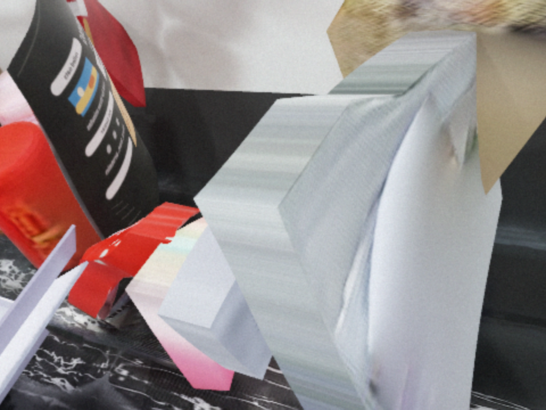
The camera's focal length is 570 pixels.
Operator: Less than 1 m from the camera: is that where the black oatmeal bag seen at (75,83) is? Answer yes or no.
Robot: Yes
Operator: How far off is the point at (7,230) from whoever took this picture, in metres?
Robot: 0.594
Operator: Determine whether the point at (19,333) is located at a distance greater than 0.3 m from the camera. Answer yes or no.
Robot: Yes
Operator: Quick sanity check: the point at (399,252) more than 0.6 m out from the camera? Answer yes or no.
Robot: No
